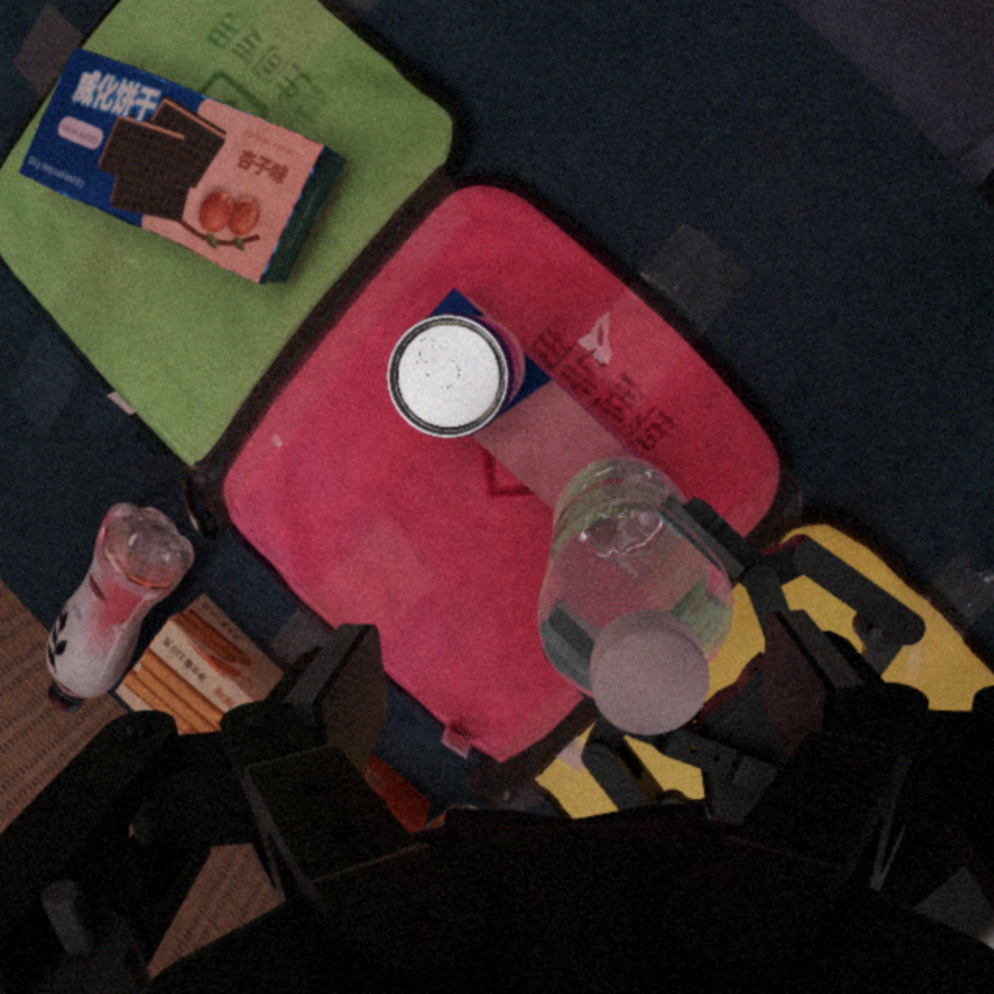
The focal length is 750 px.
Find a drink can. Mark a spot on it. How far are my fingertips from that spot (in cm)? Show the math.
Where the fingertips would meet: pixel (573, 658), depth: about 14.9 cm
Drink can: pixel (452, 356), depth: about 31.0 cm
Ahead = object depth - fingertip depth = 31.0 - 14.9 = 16.1 cm
Right of the fingertips: about -4.7 cm
Down from the fingertips: about -8.1 cm
Straight-line distance = sqrt(ahead^2 + right^2 + down^2) = sqrt(16.1^2 + (-4.7)^2 + (-8.1)^2) = 18.6 cm
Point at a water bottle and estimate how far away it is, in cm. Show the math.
Position in the image: (585, 580)
Edges: (539, 595), (705, 545)
Span in pixels = sqrt((705 - 539)^2 + (595 - 545)^2) = 173 px
Real span: about 5.8 cm
Depth = focal length * real span / span in pixels = 750 * 5.8 / 173 = 25.1 cm
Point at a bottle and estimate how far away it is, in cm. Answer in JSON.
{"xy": [81, 636], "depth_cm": 43.3}
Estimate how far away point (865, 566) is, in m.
0.475
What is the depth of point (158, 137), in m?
0.388
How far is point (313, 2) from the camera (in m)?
0.422
